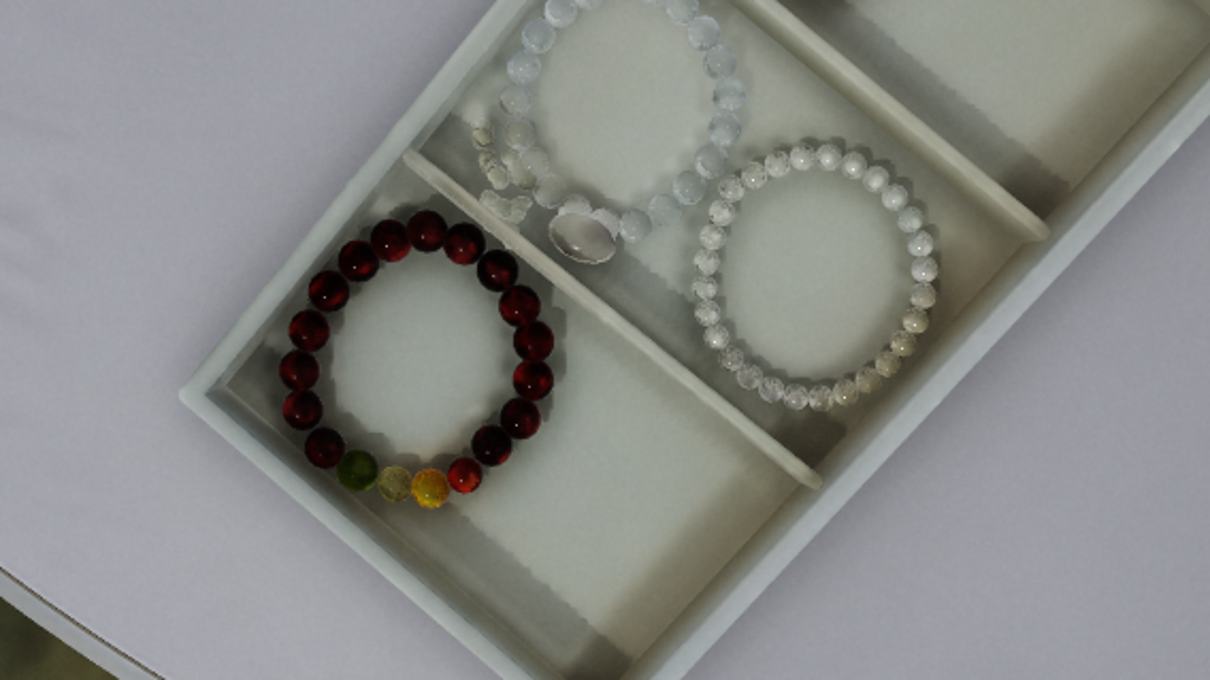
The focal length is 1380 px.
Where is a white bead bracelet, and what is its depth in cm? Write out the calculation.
Pixel: (753, 180)
Opposite edges: (804, 407), (825, 145)
Span in pixels = √((825 − 804)² + (407 − 145)²) = 263 px
Real span ≈ 6.2 cm
Distance from the camera = focal length × real span ÷ span in pixels = 1380 × 6.2 ÷ 263 = 32.5 cm
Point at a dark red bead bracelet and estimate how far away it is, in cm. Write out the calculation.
Pixel: (495, 442)
Opposite edges: (309, 461), (519, 265)
Span in pixels = √((519 − 309)² + (461 − 265)²) = 287 px
Real span ≈ 7.0 cm
Distance from the camera = focal length × real span ÷ span in pixels = 1380 × 7.0 ÷ 287 = 33.7 cm
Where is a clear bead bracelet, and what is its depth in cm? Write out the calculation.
Pixel: (586, 233)
Opposite edges: (534, 194), (703, 14)
Span in pixels = √((703 − 534)² + (194 − 14)²) = 247 px
Real span ≈ 5.6 cm
Distance from the camera = focal length × real span ÷ span in pixels = 1380 × 5.6 ÷ 247 = 31.3 cm
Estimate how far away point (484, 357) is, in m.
0.343
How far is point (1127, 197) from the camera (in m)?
0.303
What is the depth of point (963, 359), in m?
0.311
